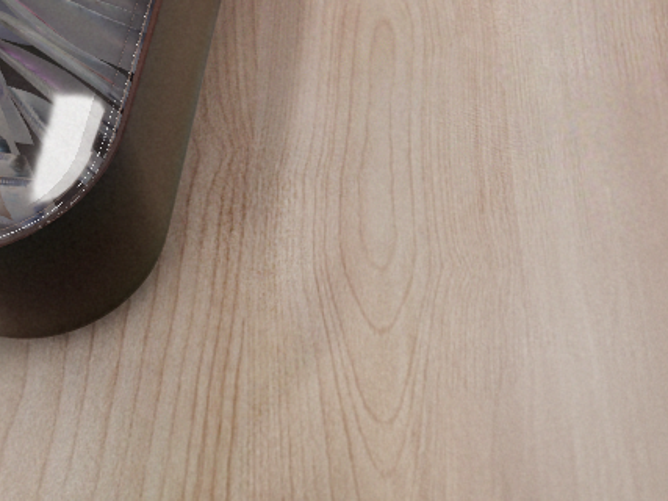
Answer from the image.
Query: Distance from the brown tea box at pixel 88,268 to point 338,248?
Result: 8.2 centimeters
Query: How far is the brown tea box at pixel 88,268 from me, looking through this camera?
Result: 24.3 centimeters
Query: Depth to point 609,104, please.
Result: 30.5 centimeters
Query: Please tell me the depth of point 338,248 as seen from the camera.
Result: 28.2 centimeters
